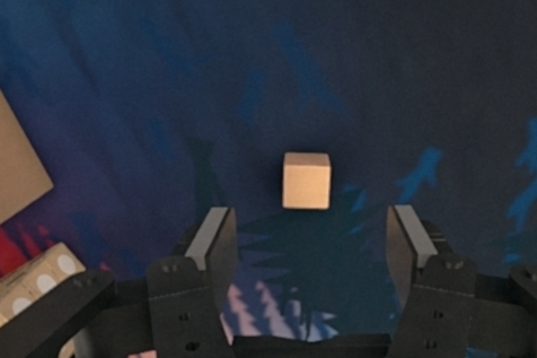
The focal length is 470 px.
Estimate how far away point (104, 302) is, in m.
0.106
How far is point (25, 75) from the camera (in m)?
0.202
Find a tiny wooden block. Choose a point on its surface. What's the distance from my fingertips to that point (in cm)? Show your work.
Where the fingertips would meet: pixel (311, 237), depth ≈ 15.7 cm
Tiny wooden block: pixel (315, 179), depth ≈ 20.2 cm
Ahead = object depth - fingertip depth = 20.2 - 15.7 = 4.5 cm
Right of the fingertips ≈ 0.2 cm
Down from the fingertips ≈ -2.1 cm
Distance = sqrt(ahead^2 + right^2 + down^2) = sqrt(4.5^2 + 0.2^2 + (-2.1)^2) = 5.0 cm
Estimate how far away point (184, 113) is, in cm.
21.0
